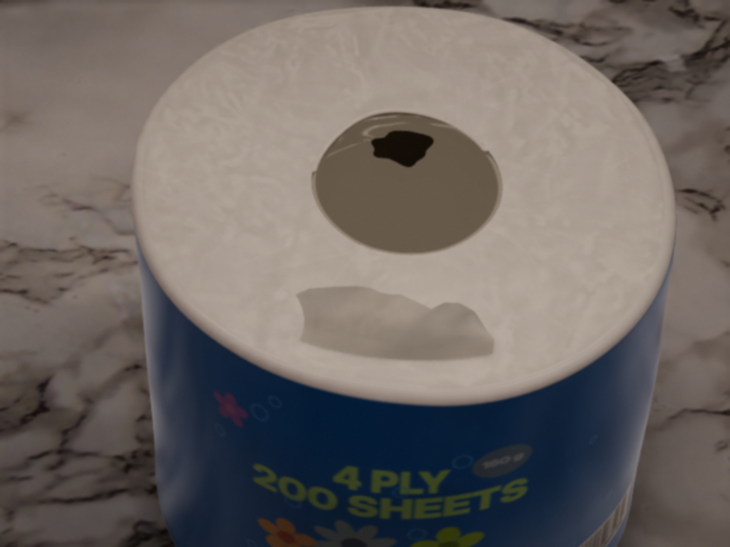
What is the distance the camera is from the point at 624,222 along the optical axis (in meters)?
0.508

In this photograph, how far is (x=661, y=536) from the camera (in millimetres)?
579

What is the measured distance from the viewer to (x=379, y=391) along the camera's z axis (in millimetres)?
479

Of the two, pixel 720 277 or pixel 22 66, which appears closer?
pixel 720 277

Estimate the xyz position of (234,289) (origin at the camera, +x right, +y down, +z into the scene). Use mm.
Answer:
(-26, 3, 492)

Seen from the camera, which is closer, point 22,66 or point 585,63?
point 585,63

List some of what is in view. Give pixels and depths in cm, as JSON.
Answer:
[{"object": "blue wrapped paper roll", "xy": [326, 232], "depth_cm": 50.4}]

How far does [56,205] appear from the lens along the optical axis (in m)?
0.640

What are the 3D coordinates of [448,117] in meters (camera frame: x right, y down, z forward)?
(0.018, -0.033, 0.525)

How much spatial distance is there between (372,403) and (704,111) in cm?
22.0

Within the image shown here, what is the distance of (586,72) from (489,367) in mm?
85

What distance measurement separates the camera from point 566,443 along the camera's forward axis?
0.505m

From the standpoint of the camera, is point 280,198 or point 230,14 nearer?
point 280,198

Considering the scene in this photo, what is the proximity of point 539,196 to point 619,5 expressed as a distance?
19.5 cm

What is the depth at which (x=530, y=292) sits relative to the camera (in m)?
0.494

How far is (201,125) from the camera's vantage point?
52.0cm

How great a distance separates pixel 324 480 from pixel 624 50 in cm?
22.4

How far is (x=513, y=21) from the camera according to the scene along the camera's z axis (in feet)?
2.258
